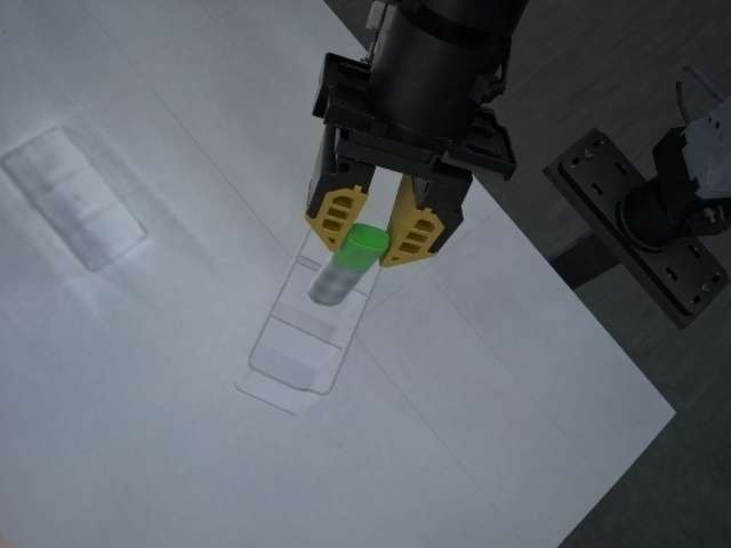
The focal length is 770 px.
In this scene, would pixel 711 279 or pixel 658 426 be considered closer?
pixel 658 426

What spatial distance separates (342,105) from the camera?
36.6cm

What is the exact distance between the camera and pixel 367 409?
645mm

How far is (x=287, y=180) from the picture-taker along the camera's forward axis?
69.0 cm

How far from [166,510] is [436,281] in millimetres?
299

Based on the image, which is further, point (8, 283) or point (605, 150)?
point (605, 150)

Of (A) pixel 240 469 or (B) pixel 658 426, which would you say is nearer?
(A) pixel 240 469

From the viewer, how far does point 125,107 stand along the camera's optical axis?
26.36 inches

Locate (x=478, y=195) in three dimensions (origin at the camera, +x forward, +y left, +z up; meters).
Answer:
(0.740, -0.108, 0.075)

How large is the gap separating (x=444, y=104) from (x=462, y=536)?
402 millimetres

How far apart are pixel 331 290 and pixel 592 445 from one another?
0.326 meters

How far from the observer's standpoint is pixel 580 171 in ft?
2.524

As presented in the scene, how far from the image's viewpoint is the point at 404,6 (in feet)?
1.196

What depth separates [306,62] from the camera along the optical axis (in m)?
0.734

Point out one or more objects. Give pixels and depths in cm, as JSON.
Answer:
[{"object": "highlighter cap", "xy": [361, 255], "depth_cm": 43.8}, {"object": "green highlighter pen", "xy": [320, 289], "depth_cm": 50.7}]

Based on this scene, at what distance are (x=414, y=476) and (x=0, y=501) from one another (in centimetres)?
31.2

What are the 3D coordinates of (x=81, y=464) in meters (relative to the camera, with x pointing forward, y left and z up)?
(0.573, 0.210, -0.141)

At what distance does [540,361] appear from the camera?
0.704 metres
